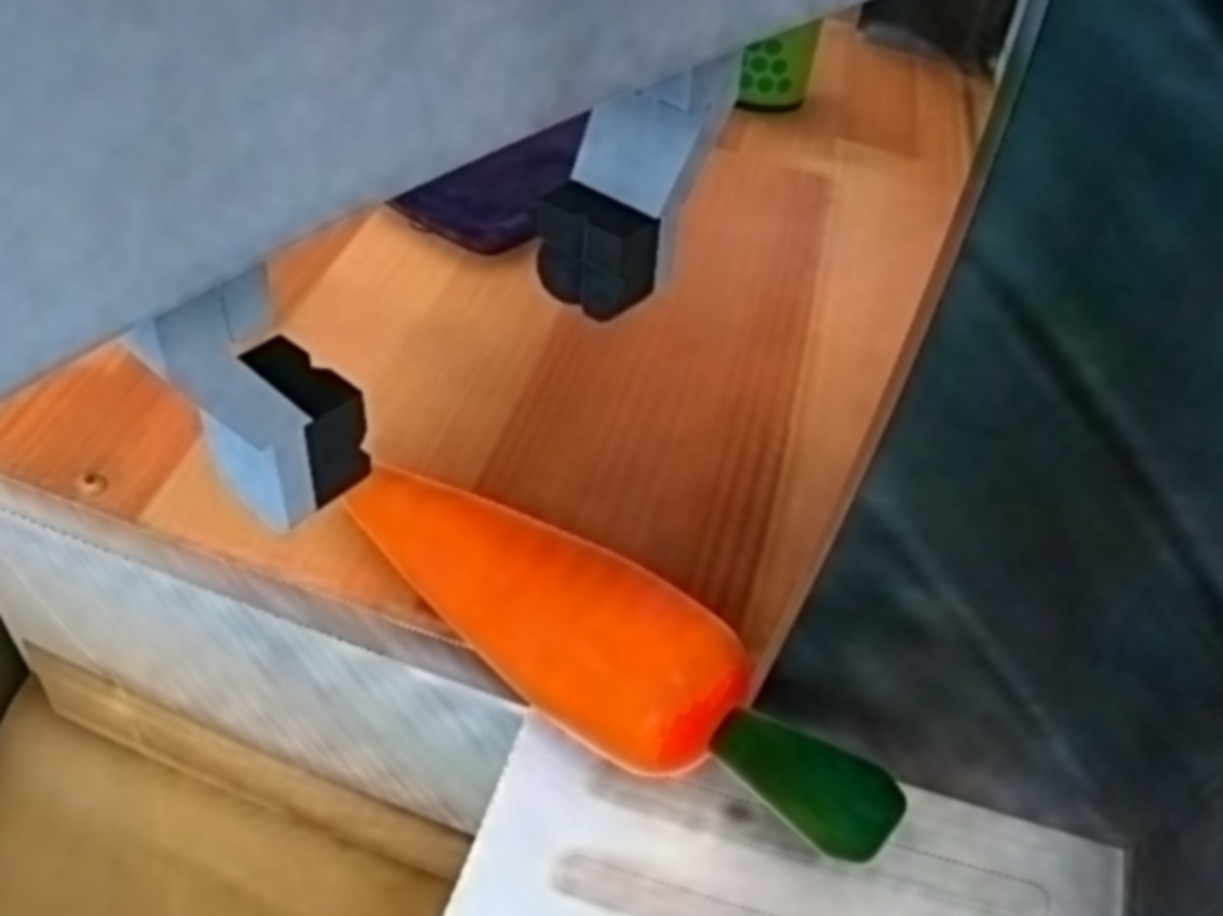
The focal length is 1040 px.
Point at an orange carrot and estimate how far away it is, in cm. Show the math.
Location: (643, 711)
Edges: (570, 734), (670, 584)
Apparent size = sqrt((670 - 570)^2 + (734 - 584)^2) = 180 px
Real size ≈ 2.8 cm
Depth = focal length * real size / apparent size = 1040 * 2.8 / 180 = 16.2 cm
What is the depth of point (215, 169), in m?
0.084
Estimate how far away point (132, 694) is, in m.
0.264
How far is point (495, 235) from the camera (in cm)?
25.6
